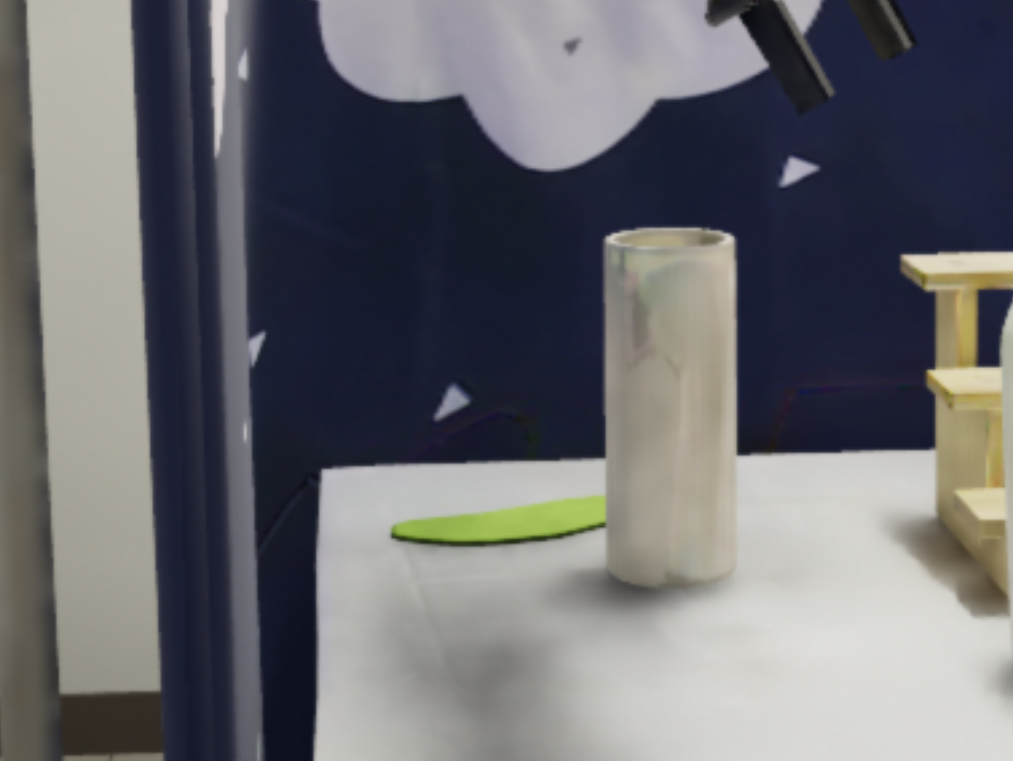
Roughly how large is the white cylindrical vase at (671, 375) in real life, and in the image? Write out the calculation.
True size: about 21.4 cm
Opposite edges: (671, 228), (671, 589)
Size in pixels = 589 - 228 = 361 px
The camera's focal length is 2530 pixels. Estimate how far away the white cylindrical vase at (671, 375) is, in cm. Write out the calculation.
Depth = focal length * true size / size in pixels = 2530 * 21.4 / 361 = 150.0 cm
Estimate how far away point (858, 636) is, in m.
1.39
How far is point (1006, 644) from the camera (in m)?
1.37
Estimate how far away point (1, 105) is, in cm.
70.1
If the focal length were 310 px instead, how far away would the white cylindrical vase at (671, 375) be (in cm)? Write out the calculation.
Depth = focal length * true size / size in pixels = 310 * 21.4 / 361 = 18.4 cm
